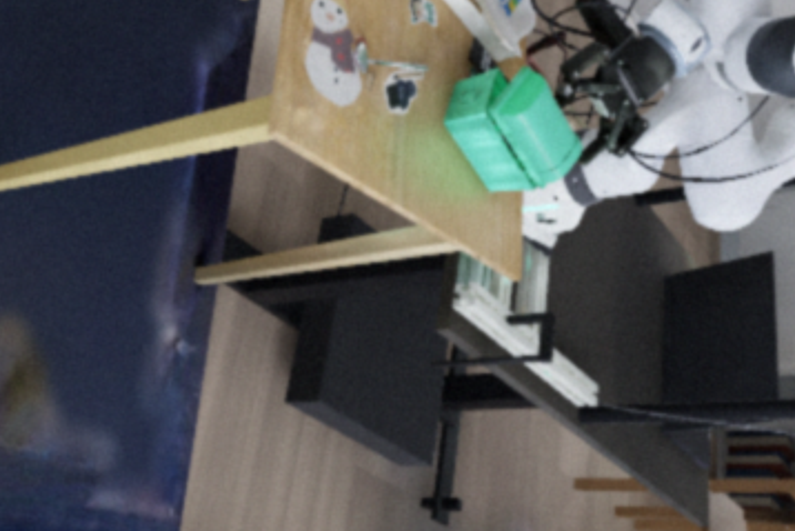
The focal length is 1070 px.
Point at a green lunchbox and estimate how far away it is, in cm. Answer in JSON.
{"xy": [467, 114], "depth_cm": 123.0}
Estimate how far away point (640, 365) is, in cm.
221.8
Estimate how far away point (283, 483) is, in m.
2.351
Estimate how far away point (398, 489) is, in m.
2.722
